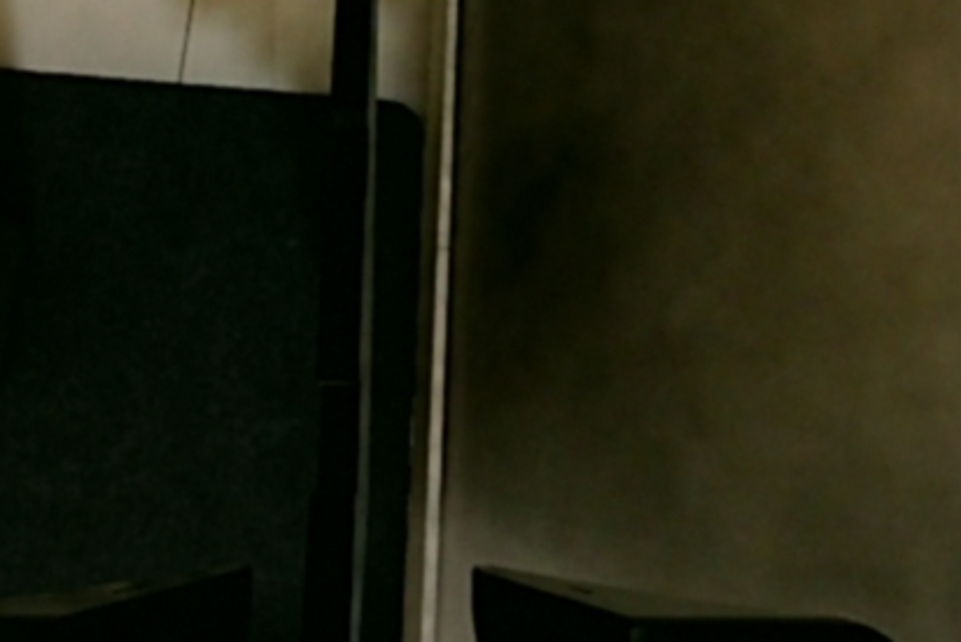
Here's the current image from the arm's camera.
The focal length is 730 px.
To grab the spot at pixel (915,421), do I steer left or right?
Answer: right
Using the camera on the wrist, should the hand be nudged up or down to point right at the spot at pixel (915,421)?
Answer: up
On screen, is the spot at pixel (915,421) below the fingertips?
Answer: no
